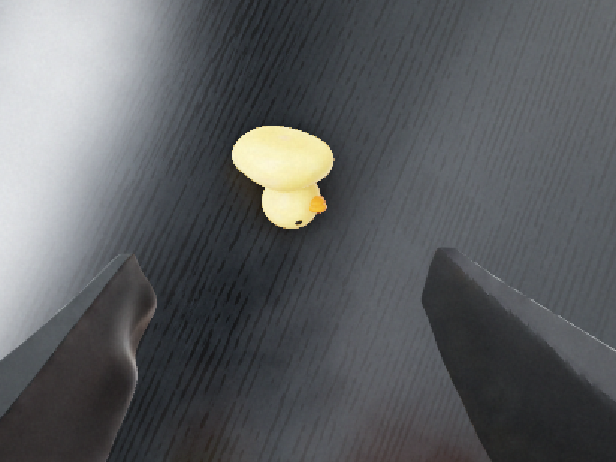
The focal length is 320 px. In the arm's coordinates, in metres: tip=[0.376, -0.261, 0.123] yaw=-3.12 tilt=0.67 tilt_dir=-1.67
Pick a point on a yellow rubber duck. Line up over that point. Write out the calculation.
Yellow rubber duck: at (265, 151)
Where the gripper would land: (267, 258)
Gap right in the image ~ -0.004 m
Gap up in the image ~ 0.047 m
Image right, in the arm's axes = (cos(yaw), sin(yaw)) = (cos(-3.12), sin(-3.12)) = (-1.000, -0.022)
Image up, in the arm's axes = (-sin(yaw), cos(yaw)) = (0.022, -1.000)
Move = gap right * image right + gap up * image up = -0.004 * (-1.000, -0.022) + 0.047 * (0.022, -1.000) = (0.005, -0.047) m
Goal = tip + move = (0.376, -0.261) + (0.005, -0.047) = (0.381, -0.308) m
Length of the move = sqrt(0.005**2 + (-0.047)**2) = 0.047 m
Lined up to begin with (within 0.02 m)? 0.047 >= 0.02, so no
